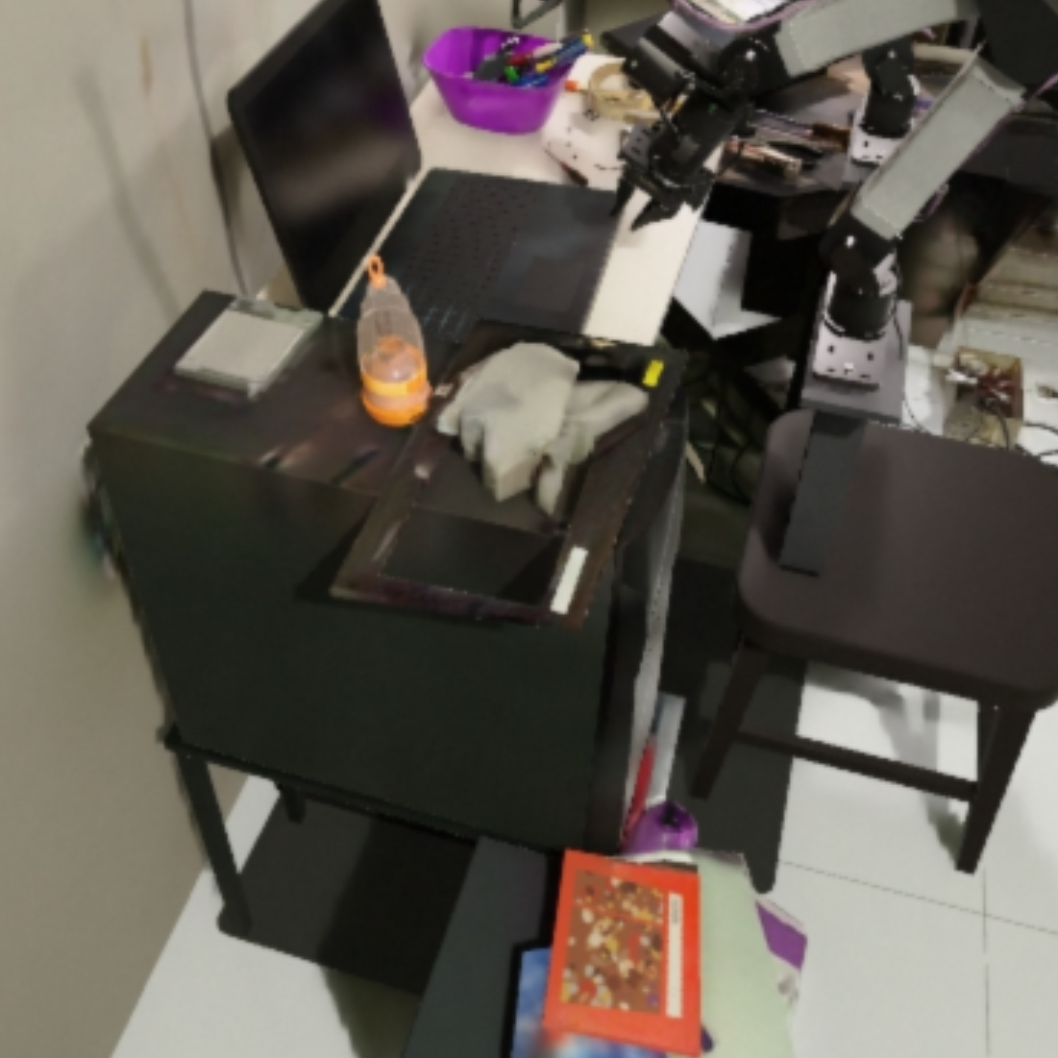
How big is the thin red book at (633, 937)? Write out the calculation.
Actual size ≈ 16.0 cm
Edge pixels: (620, 1043), (643, 865)
Size in the image = sqrt((643 - 620)^2 + (1043 - 865)^2) = 179 px
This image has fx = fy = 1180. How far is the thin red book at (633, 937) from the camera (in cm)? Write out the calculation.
Distance from the camera = focal length * actual size / size in the image = 1180 * 16.0 / 179 = 105.5 cm
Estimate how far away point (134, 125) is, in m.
1.11
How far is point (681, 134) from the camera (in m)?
1.18
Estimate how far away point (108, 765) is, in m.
1.30
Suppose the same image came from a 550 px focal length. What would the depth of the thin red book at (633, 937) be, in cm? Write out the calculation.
Distance from the camera = focal length * actual size / size in the image = 550 * 16.0 / 179 = 49.2 cm
